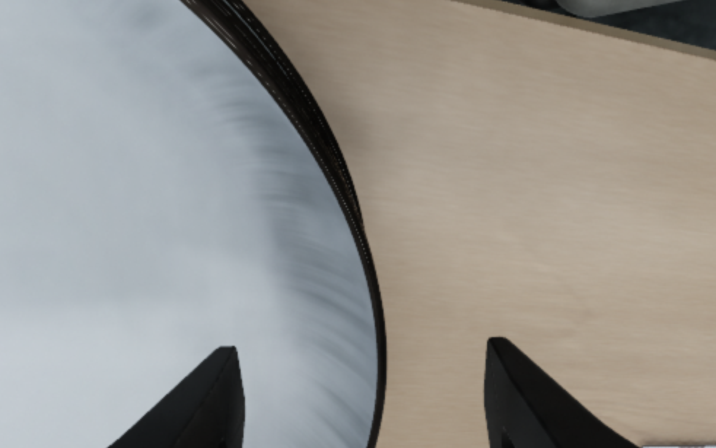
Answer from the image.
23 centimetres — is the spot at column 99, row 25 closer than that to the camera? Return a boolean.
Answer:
true
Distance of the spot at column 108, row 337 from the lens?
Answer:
13.1 centimetres
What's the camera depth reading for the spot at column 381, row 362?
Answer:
11.6 centimetres
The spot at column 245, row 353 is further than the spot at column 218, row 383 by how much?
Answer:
3.9 centimetres
